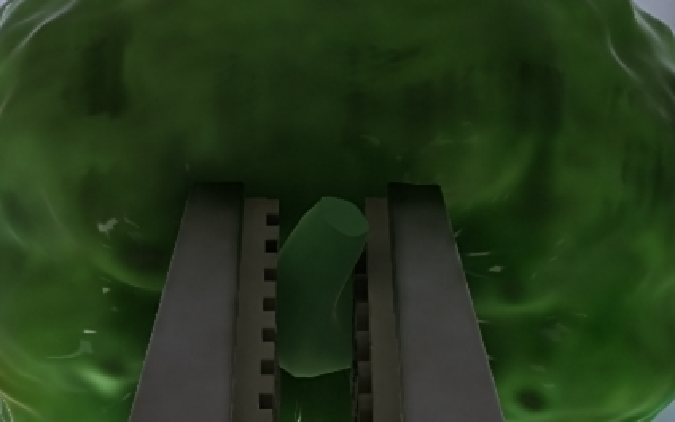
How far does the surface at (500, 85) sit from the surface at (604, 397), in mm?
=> About 36 millimeters
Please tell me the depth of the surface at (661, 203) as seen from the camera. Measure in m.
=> About 0.172 meters
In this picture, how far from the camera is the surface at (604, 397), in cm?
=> About 17.9 centimeters
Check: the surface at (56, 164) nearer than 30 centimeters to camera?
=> Yes
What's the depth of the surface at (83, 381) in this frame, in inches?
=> About 6.9 inches
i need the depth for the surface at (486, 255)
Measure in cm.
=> About 16.7 centimeters
